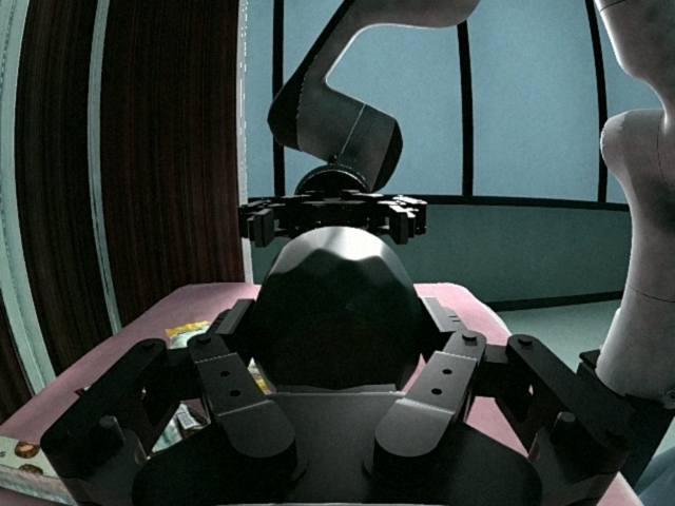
Which of the two, pixel x=403, y=213 or pixel x=249, y=466, is further from the camera? -> Farther: pixel x=403, y=213
Tell me the distance between the camera and pixel x=316, y=103. I need it in inches. -> Close to 15.6 in.
In terms of depth, which comes first from the camera: pixel x=465, y=407 or pixel x=240, y=63? -> Pixel x=465, y=407, it seems.
hey which is further back, pixel x=327, y=355 or pixel x=56, y=466 -> The more distant is pixel x=327, y=355.
I want to know how far pixel x=249, y=466 is from pixel x=327, y=355. I need it in inches. -> They're about 2.5 in apart.
What is the direct line distance between pixel x=403, y=213 and pixel x=316, y=103, in inches? -> The distance is about 9.7 in.
How far is pixel x=465, y=407 located from pixel x=240, y=63, in inches? -> Best guess: 41.6 in.
